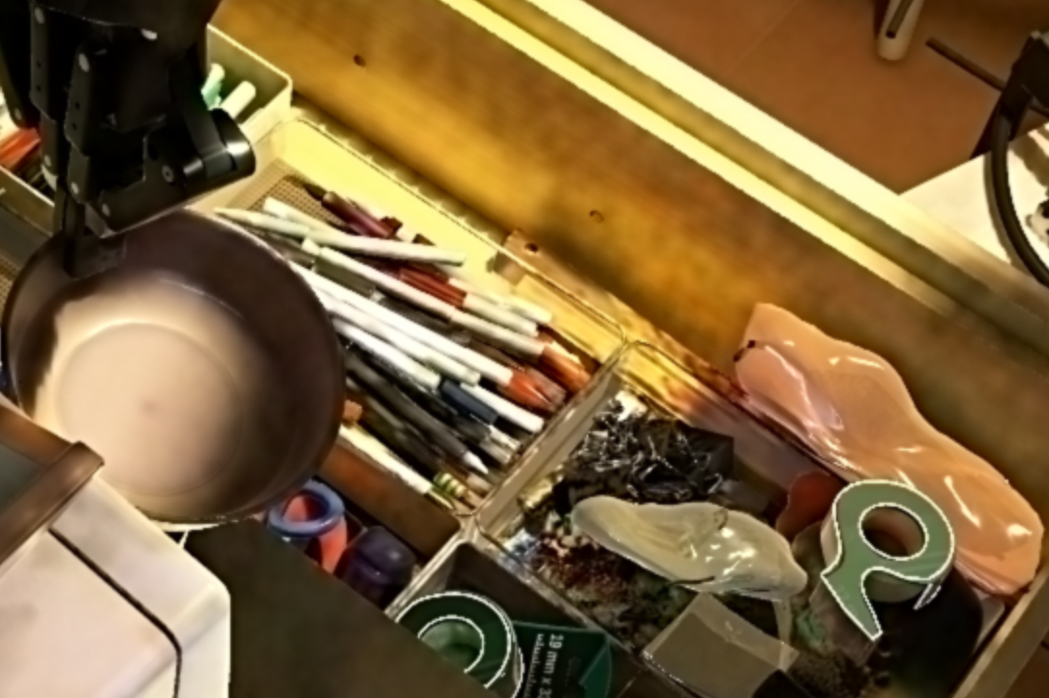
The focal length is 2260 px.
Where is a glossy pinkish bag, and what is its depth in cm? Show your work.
Pixel: (864, 397)
Edges: (743, 331), (1039, 558)
Size in pixels = √((1039 − 743)² + (558 − 331)²) = 373 px
Real size ≈ 17.7 cm
Depth = focal length × real size / size in pixels = 2260 × 17.7 / 373 = 107.2 cm
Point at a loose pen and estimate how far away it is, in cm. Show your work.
Pixel: (349, 265)
Edges: (318, 255), (540, 353)
Size in pixels = √((540 − 318)² + (353 − 255)²) = 243 px
Real size ≈ 12.6 cm
Depth = focal length × real size / size in pixels = 2260 × 12.6 / 243 = 117.2 cm
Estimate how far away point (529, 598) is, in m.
1.079
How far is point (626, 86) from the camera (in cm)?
114.0
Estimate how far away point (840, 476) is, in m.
1.120
